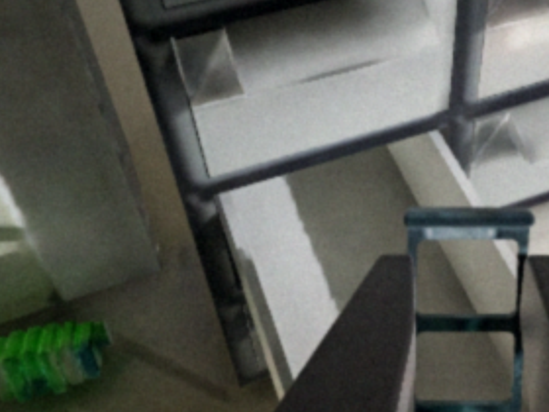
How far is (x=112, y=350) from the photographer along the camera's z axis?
21.3 cm

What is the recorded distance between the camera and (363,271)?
0.166 m

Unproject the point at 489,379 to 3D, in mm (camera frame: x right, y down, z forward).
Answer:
(41, 33, 148)

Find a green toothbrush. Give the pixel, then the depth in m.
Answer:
(0, 361), 0.197 m

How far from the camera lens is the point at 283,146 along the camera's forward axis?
14.0 centimetres

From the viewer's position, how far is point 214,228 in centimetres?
15.2

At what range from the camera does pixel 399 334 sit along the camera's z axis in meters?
0.078

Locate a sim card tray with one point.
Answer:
(467, 222)

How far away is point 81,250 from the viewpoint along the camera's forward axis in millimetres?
210

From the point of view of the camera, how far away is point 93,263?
215 millimetres

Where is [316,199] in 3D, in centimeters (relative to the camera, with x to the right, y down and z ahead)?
(1.0, -0.2, 17.9)

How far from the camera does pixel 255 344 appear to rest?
188 millimetres
